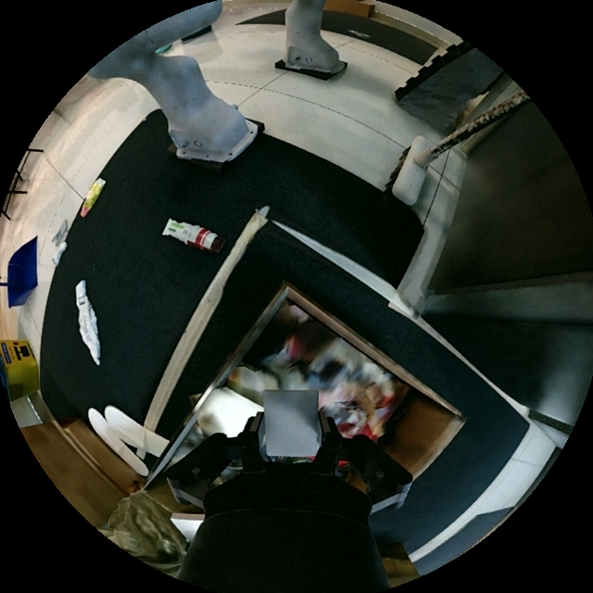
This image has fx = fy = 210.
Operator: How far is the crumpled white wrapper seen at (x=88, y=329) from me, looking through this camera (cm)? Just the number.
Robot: 37.2
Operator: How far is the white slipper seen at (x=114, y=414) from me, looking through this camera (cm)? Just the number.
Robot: 37.6
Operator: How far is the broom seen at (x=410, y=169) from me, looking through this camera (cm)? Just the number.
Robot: 31.0
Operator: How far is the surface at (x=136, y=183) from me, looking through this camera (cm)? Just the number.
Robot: 40.7
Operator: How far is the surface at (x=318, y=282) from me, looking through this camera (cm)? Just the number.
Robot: 39.9
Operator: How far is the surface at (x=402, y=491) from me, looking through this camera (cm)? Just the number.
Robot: 6.7
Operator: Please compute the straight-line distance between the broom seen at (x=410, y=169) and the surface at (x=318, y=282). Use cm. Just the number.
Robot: 29.2
